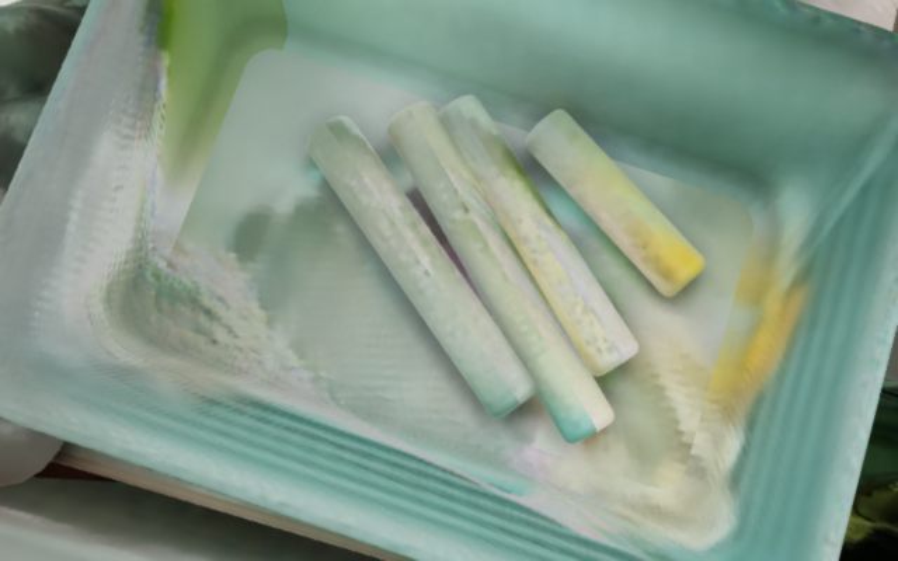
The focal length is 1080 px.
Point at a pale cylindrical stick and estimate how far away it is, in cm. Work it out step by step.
Position in the image: (362, 181)
Edges: (322, 123), (517, 405)
Size in pixels = sqrt((517 - 322)^2 + (405 - 123)^2) = 343 px
Real size: about 14.4 cm
Depth = focal length * real size / size in pixels = 1080 * 14.4 / 343 = 45.3 cm
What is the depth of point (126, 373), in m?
0.42
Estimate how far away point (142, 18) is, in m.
0.42
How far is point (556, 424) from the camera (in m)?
0.44
